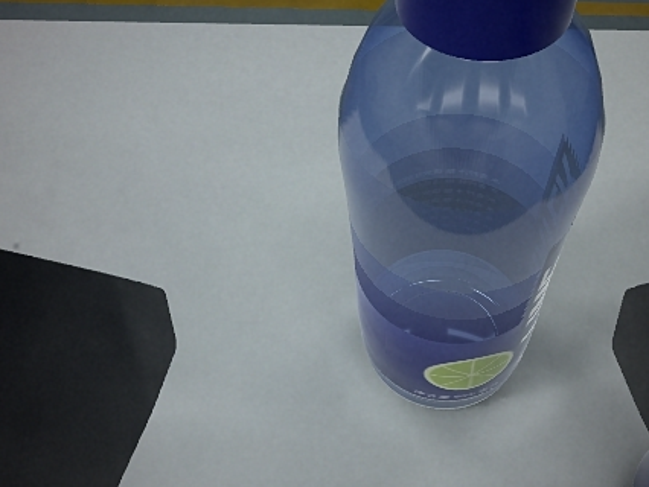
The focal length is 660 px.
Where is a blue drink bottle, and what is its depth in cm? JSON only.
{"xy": [444, 140], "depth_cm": 15.2}
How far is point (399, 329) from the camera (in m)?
0.229
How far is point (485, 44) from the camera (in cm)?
13.9
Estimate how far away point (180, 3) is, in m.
1.715
